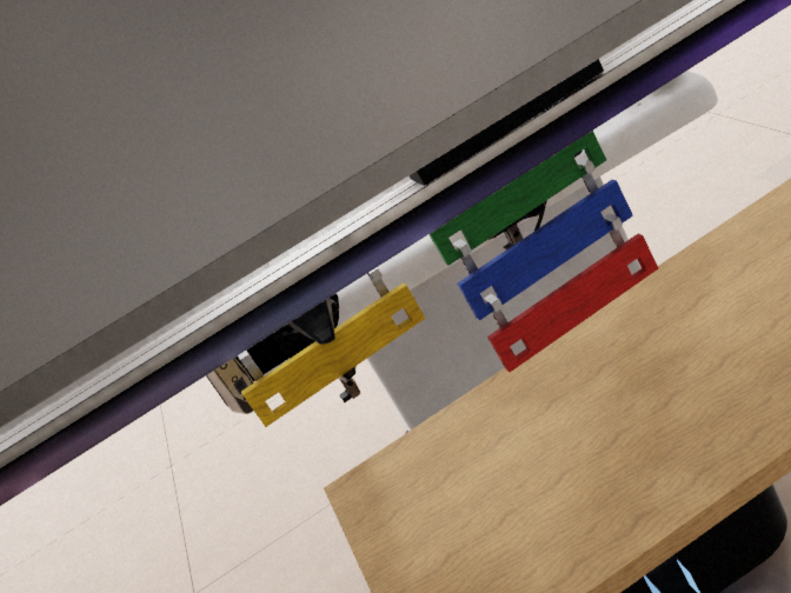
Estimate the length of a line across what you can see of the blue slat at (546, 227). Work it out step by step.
Actual span ≈ 16.1 cm
Opposite edges: (459, 287), (616, 180)
Span in pixels = √((616 - 459)² + (287 - 180)²) = 190 px
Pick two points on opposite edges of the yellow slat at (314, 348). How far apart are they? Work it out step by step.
Actual span ≈ 15.9 cm
Opposite edges: (245, 396), (407, 285)
Span in pixels = √((407 - 245)² + (396 - 285)²) = 196 px
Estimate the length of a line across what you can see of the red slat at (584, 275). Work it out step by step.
Actual span ≈ 16.1 cm
Opposite edges: (489, 340), (643, 235)
Span in pixels = √((643 - 489)² + (340 - 235)²) = 186 px
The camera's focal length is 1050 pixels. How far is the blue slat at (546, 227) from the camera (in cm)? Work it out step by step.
Distance = focal length × actual span / span in pixels = 1050 × 16.1 / 190 = 89.0 cm
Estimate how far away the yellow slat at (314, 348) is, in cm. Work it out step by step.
Distance = focal length × actual span / span in pixels = 1050 × 15.9 / 196 = 85.2 cm
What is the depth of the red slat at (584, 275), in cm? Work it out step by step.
Distance = focal length × actual span / span in pixels = 1050 × 16.1 / 186 = 90.9 cm
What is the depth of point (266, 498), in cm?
241.4
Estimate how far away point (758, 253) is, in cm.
111.8
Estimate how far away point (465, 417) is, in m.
1.118
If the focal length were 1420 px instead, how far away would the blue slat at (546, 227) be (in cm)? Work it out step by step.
Distance = focal length × actual span / span in pixels = 1420 × 16.1 / 190 = 120.3 cm
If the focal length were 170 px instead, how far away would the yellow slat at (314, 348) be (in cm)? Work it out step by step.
Distance = focal length × actual span / span in pixels = 170 × 15.9 / 196 = 13.8 cm
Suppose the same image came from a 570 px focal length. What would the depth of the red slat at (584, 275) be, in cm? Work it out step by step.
Distance = focal length × actual span / span in pixels = 570 × 16.1 / 186 = 49.3 cm
